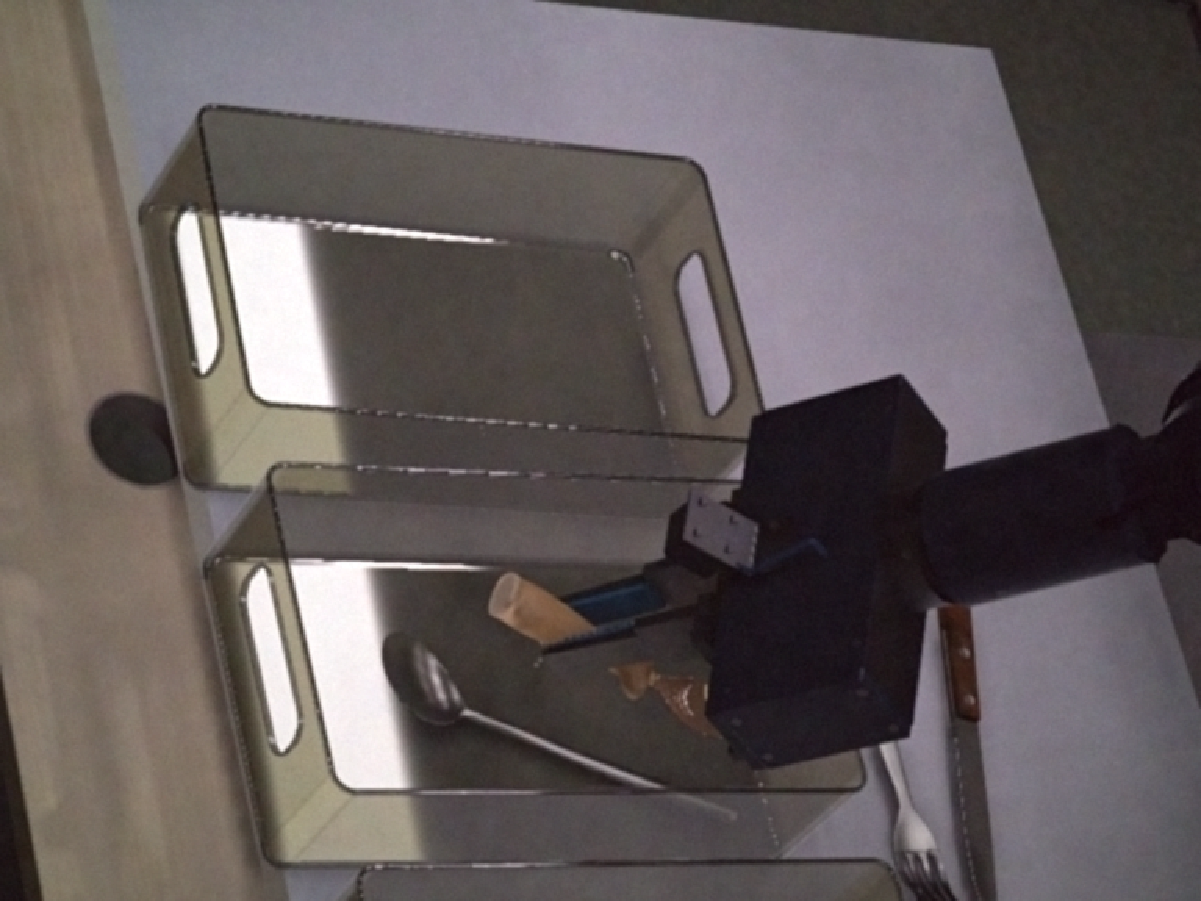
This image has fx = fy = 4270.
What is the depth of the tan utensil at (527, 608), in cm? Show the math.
Real size ≈ 3.9 cm
Edge pixels: (494, 588), (572, 635)
Size in pixels = √((572 − 494)² + (635 − 588)²) = 91 px
Distance = focal length × real size ÷ size in pixels = 4270 × 3.9 ÷ 91 = 183.0 cm
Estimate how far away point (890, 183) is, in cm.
215.0
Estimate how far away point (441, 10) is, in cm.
206.8
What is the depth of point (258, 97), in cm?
198.5
